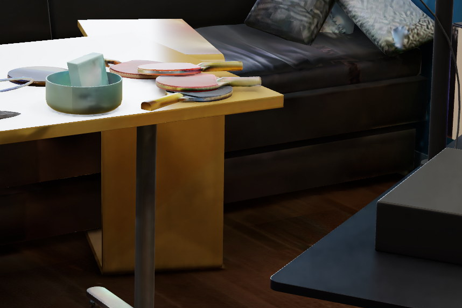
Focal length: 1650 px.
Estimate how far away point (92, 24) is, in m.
5.055
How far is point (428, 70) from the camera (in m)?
5.714
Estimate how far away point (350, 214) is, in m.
5.420
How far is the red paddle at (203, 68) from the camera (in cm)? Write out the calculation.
True size ≈ 25.6 cm
Edge pixels: (137, 70), (242, 67)
Apparent size = √((242 − 137)² + (70 − 67)²) = 105 px
Depth = focal length × true size / apparent size = 1650 × 25.6 / 105 = 402.3 cm
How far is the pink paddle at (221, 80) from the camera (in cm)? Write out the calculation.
True size ≈ 24.4 cm
Edge pixels: (155, 84), (261, 79)
Apparent size = √((261 − 155)² + (84 − 79)²) = 106 px
Depth = focal length × true size / apparent size = 1650 × 24.4 / 106 = 379.8 cm
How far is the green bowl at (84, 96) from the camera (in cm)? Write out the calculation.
True size ≈ 16.5 cm
Edge pixels: (45, 91), (122, 93)
Apparent size = √((122 − 45)² + (93 − 91)²) = 77 px
Depth = focal length × true size / apparent size = 1650 × 16.5 / 77 = 353.6 cm
